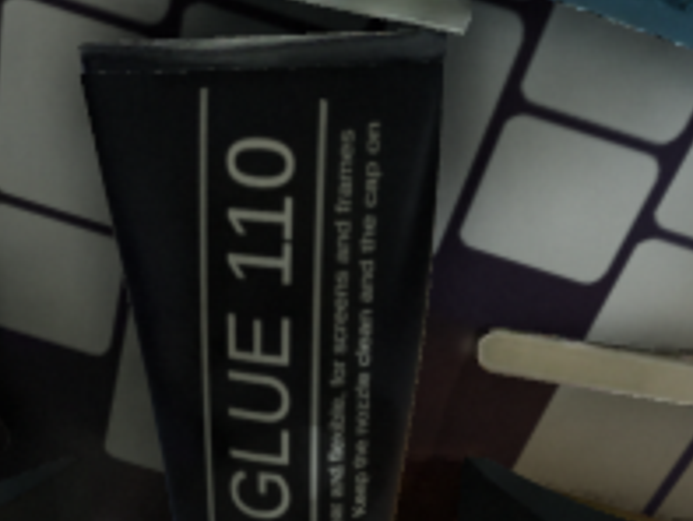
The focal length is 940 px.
Q1. How far away does the spot at pixel x=244, y=424 sit from the point where this was shot (centimetres)?
A1. Around 15.3 cm

Q2. Quick sanity check: the spot at pixel x=160, y=476 more than 9.5 cm out from the camera?
A2. Yes

Q3. How far away from the viewer does the spot at pixel x=473, y=244 sit (centimetres)?
A3. Around 16.6 cm

Q4. What depth does the camera see the spot at pixel x=233, y=276 at (centimetres)?
A4. Around 14.8 cm

